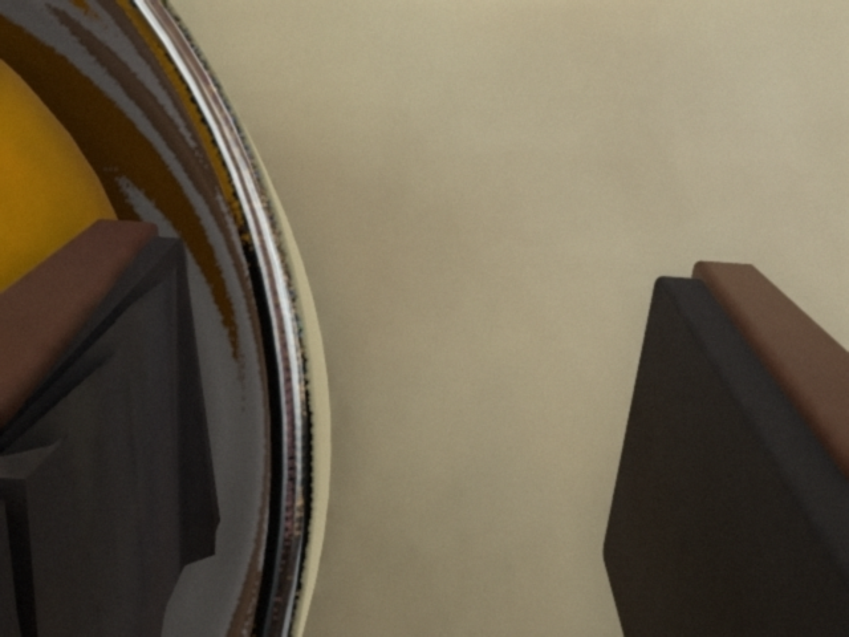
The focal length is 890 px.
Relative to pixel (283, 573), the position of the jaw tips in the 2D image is higher.
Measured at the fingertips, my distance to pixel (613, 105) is 7.7 cm.
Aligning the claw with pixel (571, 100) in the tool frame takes 2.2 cm to the right and 0.9 cm up.
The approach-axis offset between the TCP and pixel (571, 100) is 7.1 cm.
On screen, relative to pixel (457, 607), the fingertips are higher.
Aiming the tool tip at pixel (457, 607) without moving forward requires 0.5 cm to the right and 5.2 cm down.
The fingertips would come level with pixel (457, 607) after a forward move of 3.5 cm.
